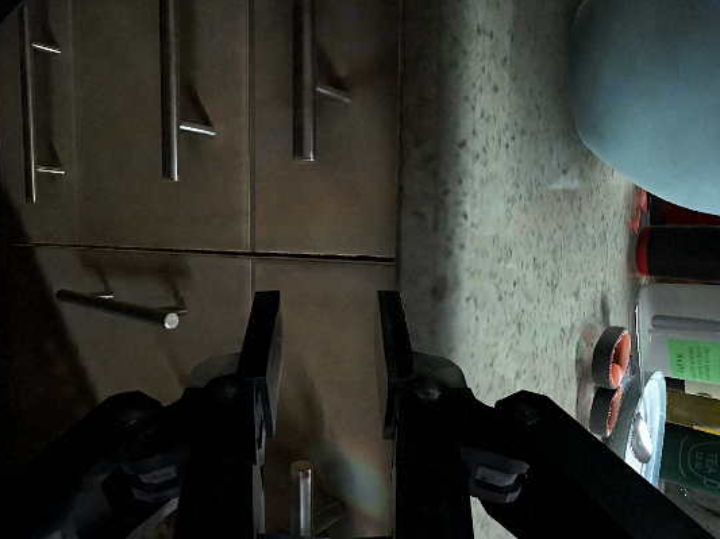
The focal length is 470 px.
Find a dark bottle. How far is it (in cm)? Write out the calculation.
Location: (684, 255)
Endpoints: (699, 225), (699, 280)
Apparent size = 280 − 225 = 55 px
Real size ≈ 4.6 cm
Distance from the camera = focal length × real size / apparent size = 470 × 4.6 / 55 = 39.3 cm
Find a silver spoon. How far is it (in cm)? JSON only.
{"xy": [640, 453], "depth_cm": 42.3}
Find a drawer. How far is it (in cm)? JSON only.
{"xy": [31, 96], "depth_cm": 50.3}
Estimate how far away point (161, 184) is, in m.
0.388
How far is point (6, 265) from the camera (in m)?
0.698
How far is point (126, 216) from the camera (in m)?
0.432
